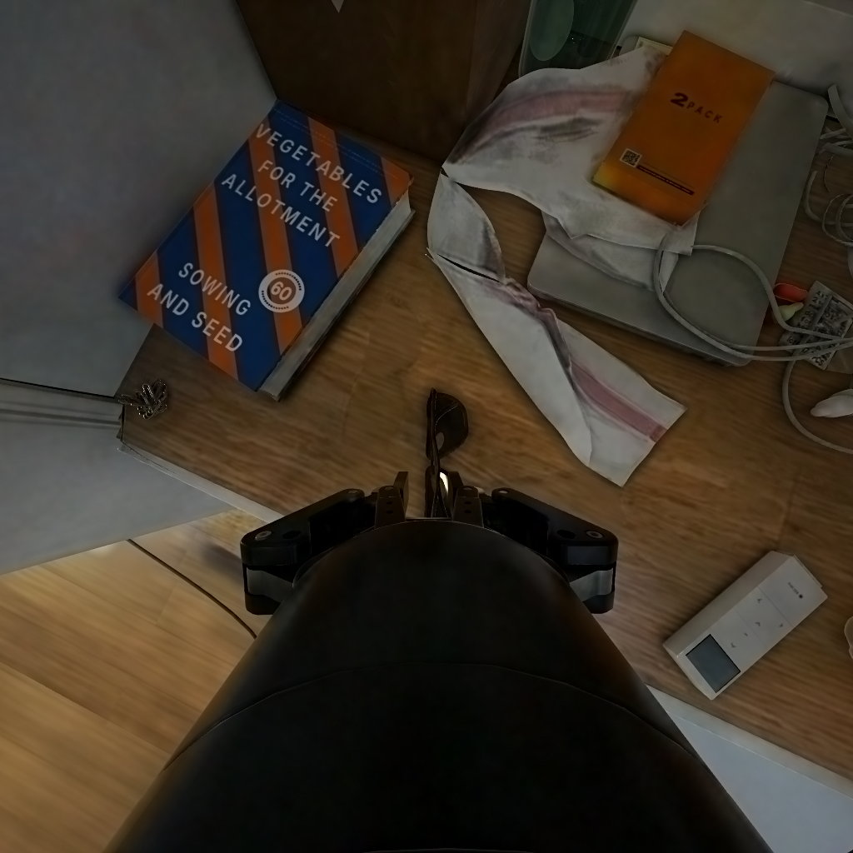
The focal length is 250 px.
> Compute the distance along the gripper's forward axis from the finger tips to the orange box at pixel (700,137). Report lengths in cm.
Around 7.5cm to go.
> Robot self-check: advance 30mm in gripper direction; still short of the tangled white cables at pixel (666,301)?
yes
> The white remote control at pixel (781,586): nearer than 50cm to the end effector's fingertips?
yes
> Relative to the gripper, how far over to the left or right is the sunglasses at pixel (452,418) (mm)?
That's 24mm right.
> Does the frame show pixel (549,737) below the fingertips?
Yes.
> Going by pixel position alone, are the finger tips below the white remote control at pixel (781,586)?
No.
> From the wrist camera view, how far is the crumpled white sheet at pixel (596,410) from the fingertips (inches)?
The gap is 6.5in.
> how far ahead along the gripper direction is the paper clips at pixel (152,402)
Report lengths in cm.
Around 6.2cm forward.
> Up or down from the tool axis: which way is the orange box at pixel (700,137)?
Move up.
